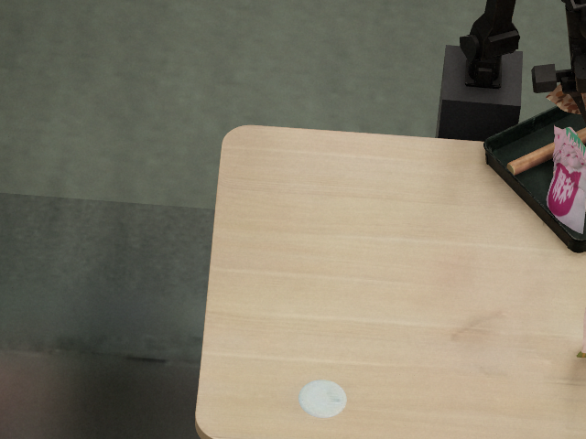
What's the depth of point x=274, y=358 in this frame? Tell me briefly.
4.3 meters or so.

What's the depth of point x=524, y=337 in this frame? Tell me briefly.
4.3 meters or so.

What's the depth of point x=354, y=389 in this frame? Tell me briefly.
4.3 meters or so.

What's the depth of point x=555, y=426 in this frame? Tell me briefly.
4.2 meters or so.

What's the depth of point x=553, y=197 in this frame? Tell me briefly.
4.5 meters or so.

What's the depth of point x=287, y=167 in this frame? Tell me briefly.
4.6 meters or so.

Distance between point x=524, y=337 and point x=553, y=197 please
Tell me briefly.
Straight line: 0.3 meters.

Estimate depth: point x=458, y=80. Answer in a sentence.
It's about 4.7 meters away.

